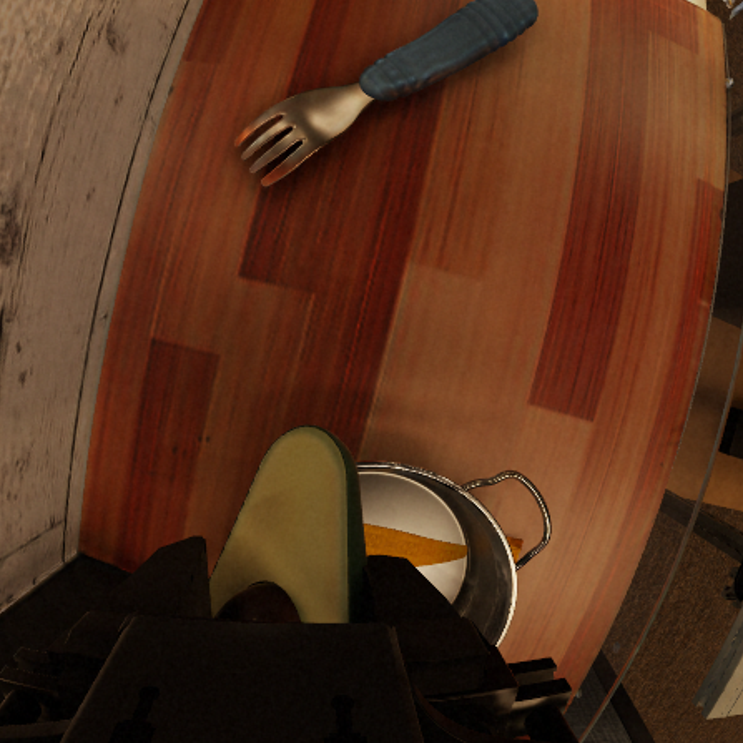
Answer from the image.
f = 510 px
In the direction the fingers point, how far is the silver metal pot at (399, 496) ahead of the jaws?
About 0.068 m.

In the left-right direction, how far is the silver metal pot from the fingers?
Right by 0.039 m.

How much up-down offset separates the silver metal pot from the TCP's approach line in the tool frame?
Up by 0.002 m.

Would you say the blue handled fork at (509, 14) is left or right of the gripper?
Right.

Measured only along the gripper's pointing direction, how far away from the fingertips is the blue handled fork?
About 0.058 m.

